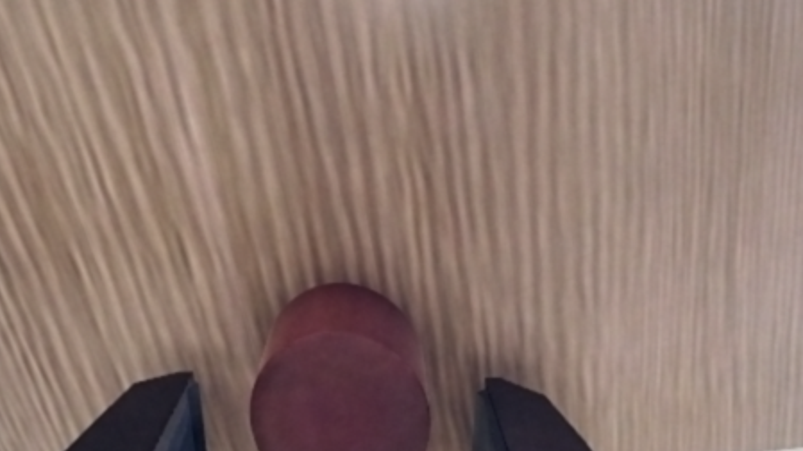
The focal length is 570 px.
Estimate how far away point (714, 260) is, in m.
0.114
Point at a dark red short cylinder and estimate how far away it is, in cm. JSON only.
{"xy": [355, 382], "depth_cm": 10.3}
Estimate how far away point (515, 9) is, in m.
0.098
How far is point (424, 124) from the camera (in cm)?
10.5
